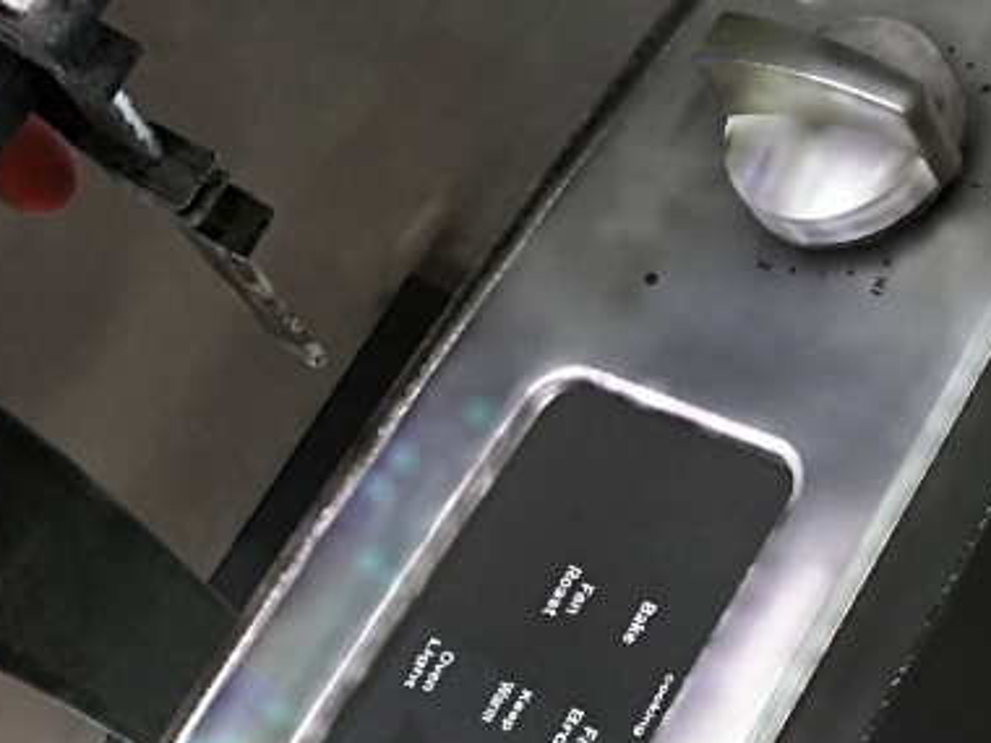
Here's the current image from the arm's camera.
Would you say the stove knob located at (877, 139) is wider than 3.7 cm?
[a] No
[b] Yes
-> [b] Yes
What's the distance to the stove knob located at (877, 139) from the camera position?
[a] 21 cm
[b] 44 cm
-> [b] 44 cm
